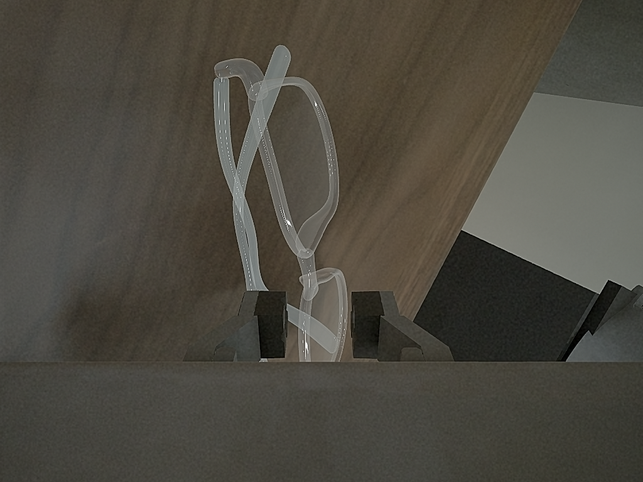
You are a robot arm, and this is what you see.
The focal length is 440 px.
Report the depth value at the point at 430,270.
I'd estimate 244mm.
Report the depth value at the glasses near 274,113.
I'd estimate 131mm.
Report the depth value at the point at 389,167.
I'd estimate 199mm.
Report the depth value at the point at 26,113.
I'd estimate 120mm.
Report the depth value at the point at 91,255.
I'd estimate 144mm.
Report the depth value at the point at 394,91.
I'd estimate 184mm.
